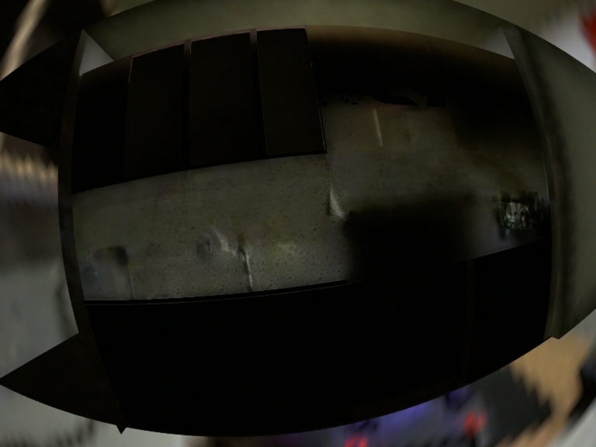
From the viewpoint of this photo, the surface at (333, 136) is 1185 mm away.
From where the picture was taken, the surface at (164, 168) is about 1133 mm away.
From the surface at (318, 419) to the surface at (530, 78) it is 2798 mm.
The segment joining the surface at (206, 260) and the surface at (333, 136) has a length of 813 mm.
